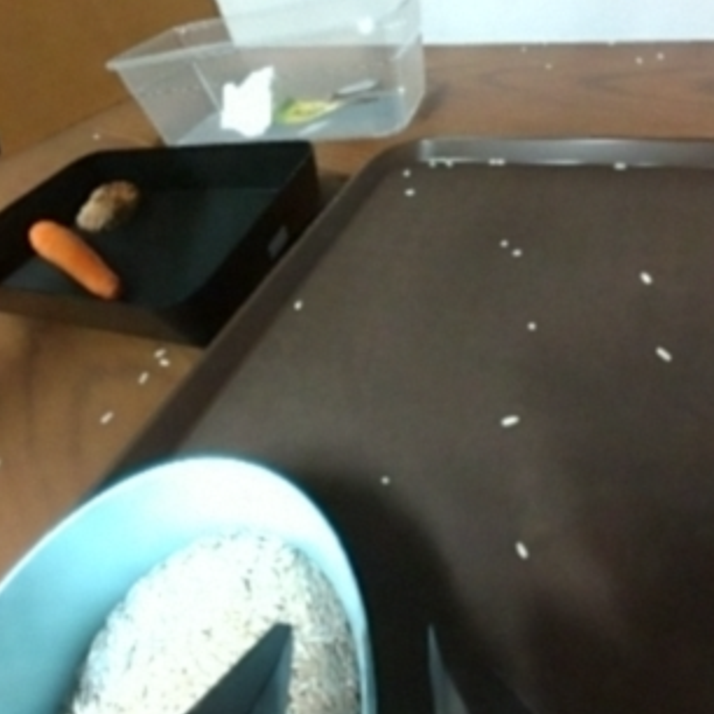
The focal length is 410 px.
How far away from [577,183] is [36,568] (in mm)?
330

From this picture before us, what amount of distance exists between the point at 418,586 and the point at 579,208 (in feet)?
0.748

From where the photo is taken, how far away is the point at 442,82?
0.422 metres

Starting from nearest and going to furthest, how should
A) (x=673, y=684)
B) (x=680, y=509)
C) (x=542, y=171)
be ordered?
(x=673, y=684), (x=680, y=509), (x=542, y=171)

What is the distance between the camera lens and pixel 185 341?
245mm

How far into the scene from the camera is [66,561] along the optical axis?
14.8cm

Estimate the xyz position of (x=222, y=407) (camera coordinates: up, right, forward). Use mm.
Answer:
(-21, -68, 219)

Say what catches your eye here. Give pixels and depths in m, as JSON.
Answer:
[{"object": "brown food scrap", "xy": [103, 208], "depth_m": 0.349}, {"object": "clear plastic bin", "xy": [346, 82], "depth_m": 0.332}, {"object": "orange carrot", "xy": [54, 243], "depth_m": 0.314}, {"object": "light blue bowl", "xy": [15, 684], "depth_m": 0.141}]

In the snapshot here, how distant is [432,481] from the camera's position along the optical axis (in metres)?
0.173

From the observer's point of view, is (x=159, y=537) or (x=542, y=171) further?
(x=542, y=171)

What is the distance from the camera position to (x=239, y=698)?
0.247 feet

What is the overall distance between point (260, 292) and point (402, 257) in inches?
3.58

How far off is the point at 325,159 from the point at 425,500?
1.058ft

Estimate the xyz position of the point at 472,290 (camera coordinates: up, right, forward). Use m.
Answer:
(0.041, 0.065, 0.225)

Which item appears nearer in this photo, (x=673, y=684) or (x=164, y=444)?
(x=673, y=684)

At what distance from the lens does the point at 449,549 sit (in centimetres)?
15.8

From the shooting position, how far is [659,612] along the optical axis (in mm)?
135

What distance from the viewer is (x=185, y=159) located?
357mm
